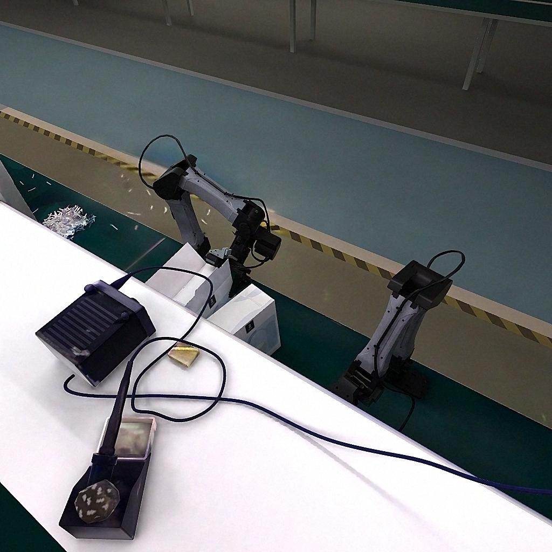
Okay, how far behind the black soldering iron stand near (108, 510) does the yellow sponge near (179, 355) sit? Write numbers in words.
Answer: twenty centimetres
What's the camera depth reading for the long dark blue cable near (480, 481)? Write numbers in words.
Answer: forty-five centimetres
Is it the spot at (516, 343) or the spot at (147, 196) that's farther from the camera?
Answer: the spot at (147, 196)
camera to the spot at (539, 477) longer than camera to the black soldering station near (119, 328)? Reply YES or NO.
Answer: YES
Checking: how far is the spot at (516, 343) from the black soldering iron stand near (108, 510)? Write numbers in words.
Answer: two hundred four centimetres
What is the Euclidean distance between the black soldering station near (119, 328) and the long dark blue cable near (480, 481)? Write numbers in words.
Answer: fifty-three centimetres
